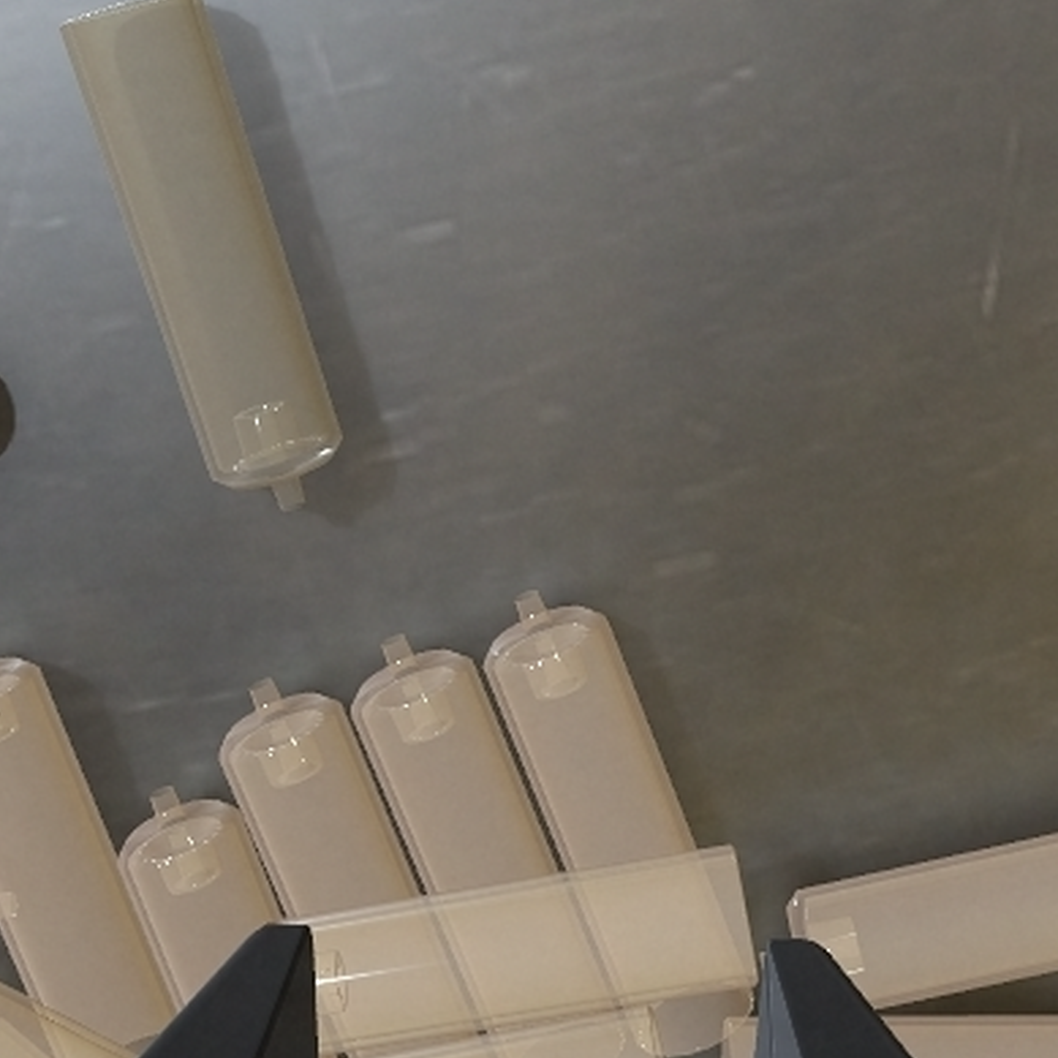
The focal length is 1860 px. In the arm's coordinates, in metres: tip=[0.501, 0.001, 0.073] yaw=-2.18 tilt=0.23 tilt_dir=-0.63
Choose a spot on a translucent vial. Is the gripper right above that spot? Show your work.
Translucent vial: at (286, 417)
Spot straight below the gripper: (550, 529)
Error right in the picture ≈ -0.028 m
Error up in the picture ≈ 0.015 m
Picture right, in the arm's axes = (cos(yaw), sin(yaw)) = (cos(-2.18), sin(-2.18)) = (-0.572, -0.820)
Picture up, in the arm's axes = (-sin(yaw), cos(yaw)) = (0.820, -0.572)
Move = error right * picture right + error up * picture up = -0.028 * (-0.572, -0.820) + 0.015 * (0.820, -0.572) = (0.028, 0.014) m
Target = tip + move = (0.501, 0.001) + (0.028, 0.014) = (0.529, 0.015) m
Distance to move = sqrt(0.028^2 + 0.014^2) = 0.031 m
Lined up (within 0.02 m)? 0.031 >= 0.02, so no
